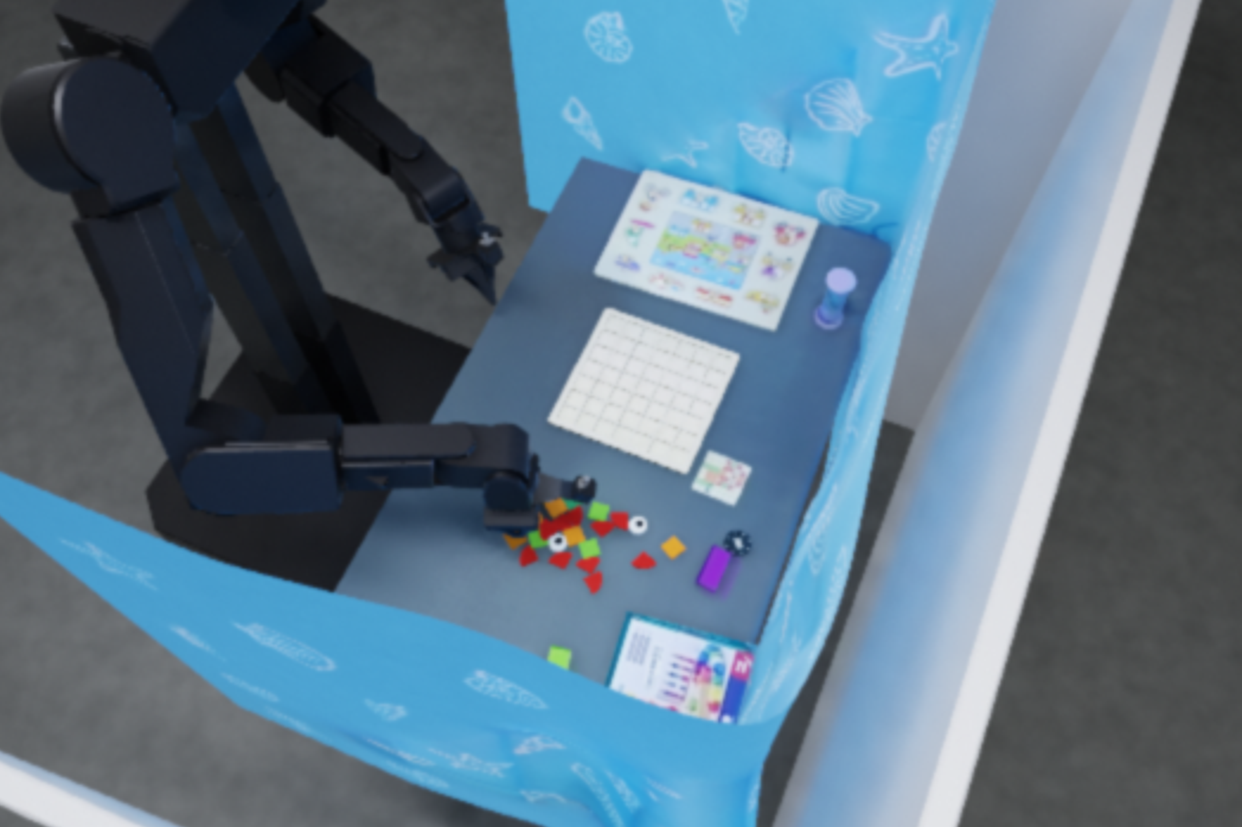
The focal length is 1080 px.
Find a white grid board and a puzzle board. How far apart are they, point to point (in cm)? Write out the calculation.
White grid board: at (641, 394), depth ≈ 158.8 cm
Puzzle board: at (719, 257), depth ≈ 168.6 cm
Difference across the image ≈ 26.1 cm
Depth difference = 168.6 - 158.8 = 9.8 cm
Straight-line distance = √(difference across the image² + depth difference²) = √(26.1² + 9.8²) = 27.9 cm
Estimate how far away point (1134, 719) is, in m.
2.170
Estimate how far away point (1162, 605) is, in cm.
226.7
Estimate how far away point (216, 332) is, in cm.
250.4
